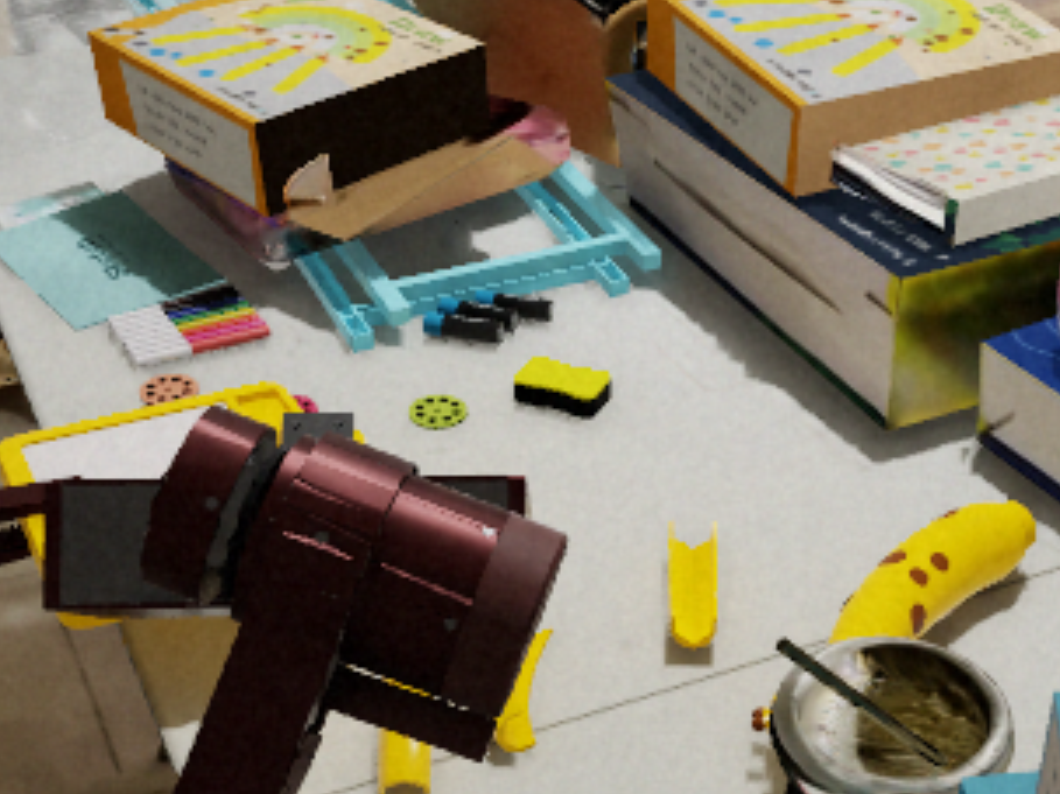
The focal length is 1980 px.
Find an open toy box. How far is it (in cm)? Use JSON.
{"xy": [236, 89], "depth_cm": 121.3}
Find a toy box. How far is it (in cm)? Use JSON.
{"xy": [851, 22], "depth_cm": 123.1}
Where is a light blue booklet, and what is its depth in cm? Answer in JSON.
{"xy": [120, 278], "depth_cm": 125.8}
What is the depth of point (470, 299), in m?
1.243
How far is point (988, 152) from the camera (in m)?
1.155
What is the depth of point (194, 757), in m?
0.504
